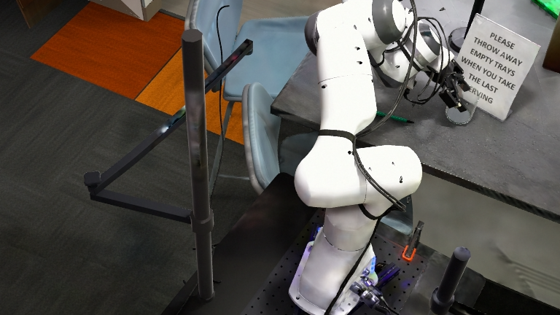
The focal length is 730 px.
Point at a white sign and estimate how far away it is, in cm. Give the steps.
Pixel: (504, 67)
Endpoints: (458, 54), (523, 82)
Apparent span = √((523 - 458)² + (82 - 54)²) = 71 px
Real span ≈ 20.5 cm
Distance from the camera = focal length · real span / apparent span = 730 · 20.5 / 71 = 210.8 cm
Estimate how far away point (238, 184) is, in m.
3.17
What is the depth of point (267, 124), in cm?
230.7
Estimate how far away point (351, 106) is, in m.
1.40
